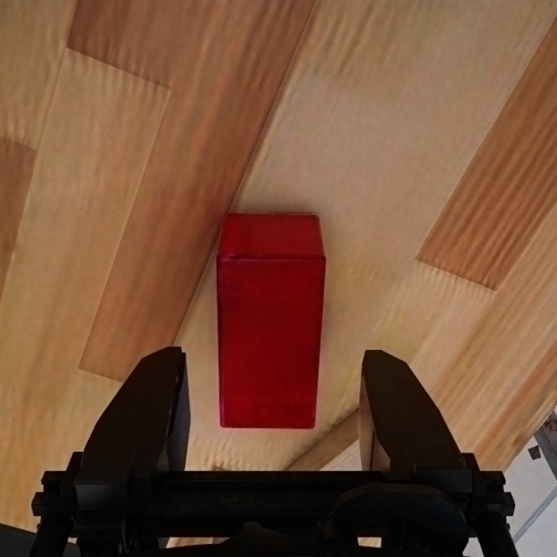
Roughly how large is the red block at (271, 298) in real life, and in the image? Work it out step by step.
Real size ≈ 6.6 cm
Endpoints: (271, 214), (271, 429)
Apparent size = 429 - 214 = 215 px
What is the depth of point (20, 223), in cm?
20.1
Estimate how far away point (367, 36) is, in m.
0.176
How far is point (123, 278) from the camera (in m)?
0.211
